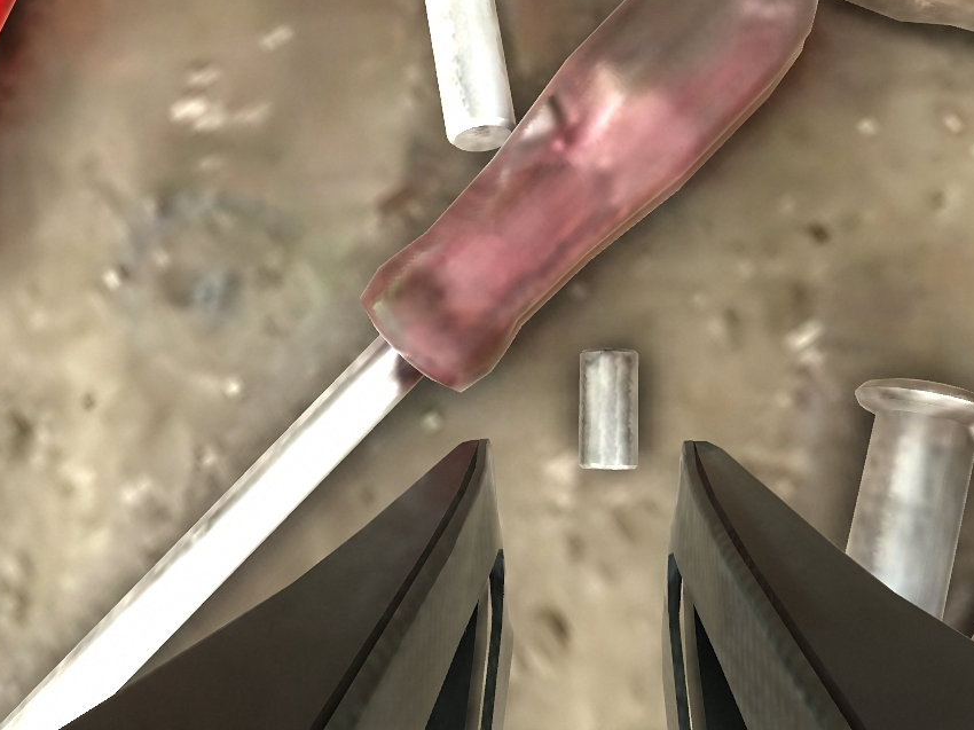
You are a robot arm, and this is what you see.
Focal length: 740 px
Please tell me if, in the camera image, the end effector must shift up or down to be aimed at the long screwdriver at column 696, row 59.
Up.
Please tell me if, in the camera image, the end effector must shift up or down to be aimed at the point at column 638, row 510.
Down.
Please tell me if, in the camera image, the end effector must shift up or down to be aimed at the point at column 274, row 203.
Up.
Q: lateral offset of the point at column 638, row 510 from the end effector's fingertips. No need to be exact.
Right 1 cm.
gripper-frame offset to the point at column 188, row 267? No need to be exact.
Left 7 cm, up 0 cm, forward 6 cm.
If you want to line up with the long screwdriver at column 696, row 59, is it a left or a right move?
Right.
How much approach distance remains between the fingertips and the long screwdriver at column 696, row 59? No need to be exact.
5 cm.
